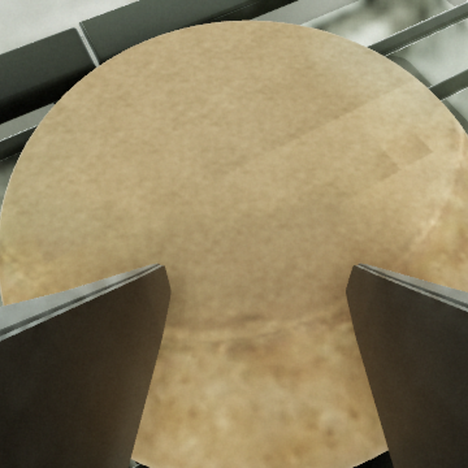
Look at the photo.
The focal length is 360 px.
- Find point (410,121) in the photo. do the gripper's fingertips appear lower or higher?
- Lower.
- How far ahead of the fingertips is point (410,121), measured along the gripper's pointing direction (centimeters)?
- Approximately 7.6 cm.
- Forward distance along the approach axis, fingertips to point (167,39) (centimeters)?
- Approximately 11.6 cm.
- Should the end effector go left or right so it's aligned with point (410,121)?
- Right.
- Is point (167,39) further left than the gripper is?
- Yes.
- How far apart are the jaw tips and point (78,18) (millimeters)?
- Approximately 229 mm.
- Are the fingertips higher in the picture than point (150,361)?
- Yes.
